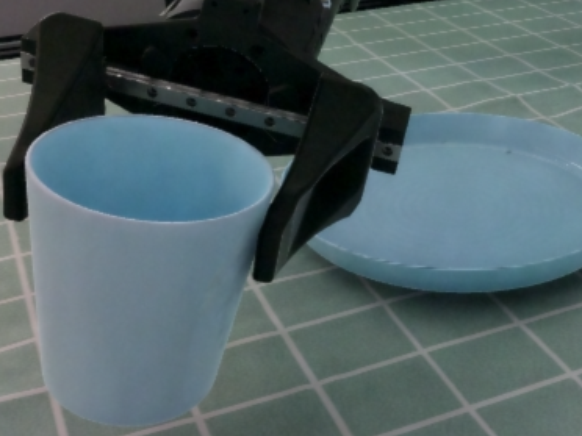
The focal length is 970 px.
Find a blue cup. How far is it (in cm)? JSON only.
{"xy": [143, 288], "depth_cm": 27.7}
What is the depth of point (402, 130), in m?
0.36
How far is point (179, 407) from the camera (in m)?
0.31
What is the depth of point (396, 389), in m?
0.38
